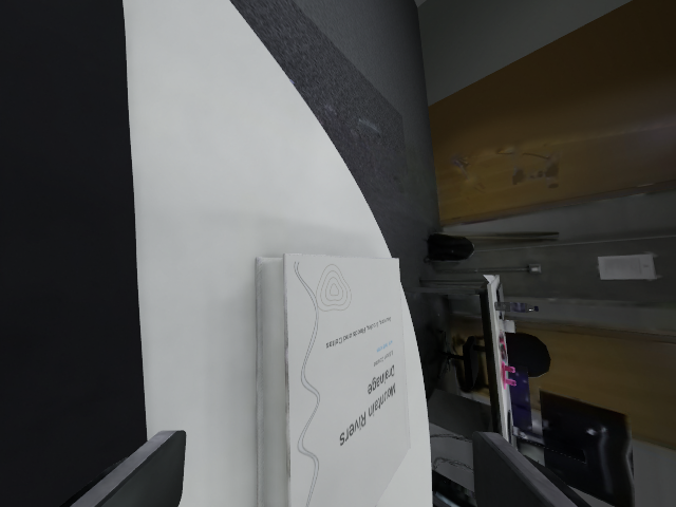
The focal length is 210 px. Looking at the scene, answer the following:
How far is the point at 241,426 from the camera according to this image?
0.497 ft

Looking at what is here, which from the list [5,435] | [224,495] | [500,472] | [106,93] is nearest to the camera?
[500,472]

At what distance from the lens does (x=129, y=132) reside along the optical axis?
0.118m

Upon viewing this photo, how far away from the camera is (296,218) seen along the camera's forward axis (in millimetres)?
205

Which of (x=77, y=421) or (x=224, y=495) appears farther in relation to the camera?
(x=224, y=495)

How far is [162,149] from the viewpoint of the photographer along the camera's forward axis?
130mm

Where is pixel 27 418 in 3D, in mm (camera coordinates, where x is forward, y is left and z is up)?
(87, 127, -68)

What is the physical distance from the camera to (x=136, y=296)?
0.376 ft

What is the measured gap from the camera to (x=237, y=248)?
0.160 m

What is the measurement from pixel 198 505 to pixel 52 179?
195 mm

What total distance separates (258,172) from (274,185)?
16mm

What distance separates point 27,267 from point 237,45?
0.201 meters

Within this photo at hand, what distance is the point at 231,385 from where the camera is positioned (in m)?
0.149

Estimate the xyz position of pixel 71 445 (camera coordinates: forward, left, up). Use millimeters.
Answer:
(95, 119, -85)

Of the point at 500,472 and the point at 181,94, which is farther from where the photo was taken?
the point at 181,94

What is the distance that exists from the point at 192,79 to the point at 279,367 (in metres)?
0.210

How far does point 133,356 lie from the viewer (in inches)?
4.40
